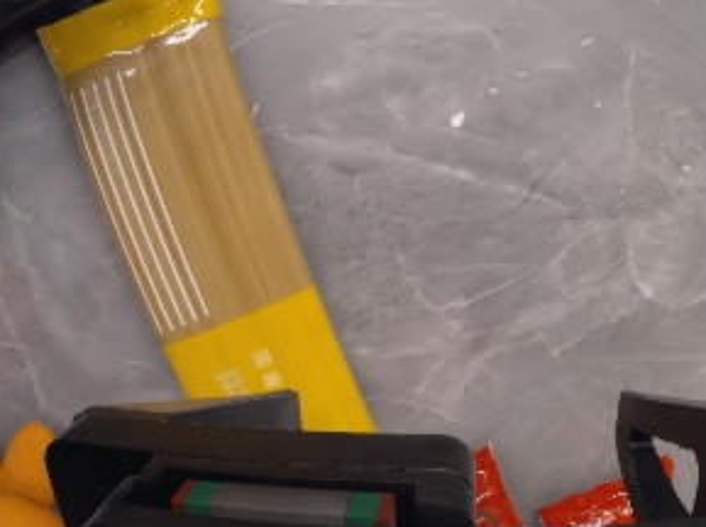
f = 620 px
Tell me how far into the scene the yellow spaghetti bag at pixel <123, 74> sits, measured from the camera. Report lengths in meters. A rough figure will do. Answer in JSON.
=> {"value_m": 0.24}
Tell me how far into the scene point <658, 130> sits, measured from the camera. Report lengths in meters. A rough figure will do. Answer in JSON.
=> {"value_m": 0.30}
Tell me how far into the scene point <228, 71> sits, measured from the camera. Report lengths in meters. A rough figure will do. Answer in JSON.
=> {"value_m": 0.25}
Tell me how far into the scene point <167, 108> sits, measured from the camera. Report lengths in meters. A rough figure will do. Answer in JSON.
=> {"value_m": 0.25}
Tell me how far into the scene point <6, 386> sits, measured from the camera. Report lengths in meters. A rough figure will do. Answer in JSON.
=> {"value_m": 0.28}
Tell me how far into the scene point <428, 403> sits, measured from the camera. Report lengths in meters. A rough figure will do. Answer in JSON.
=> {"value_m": 0.31}
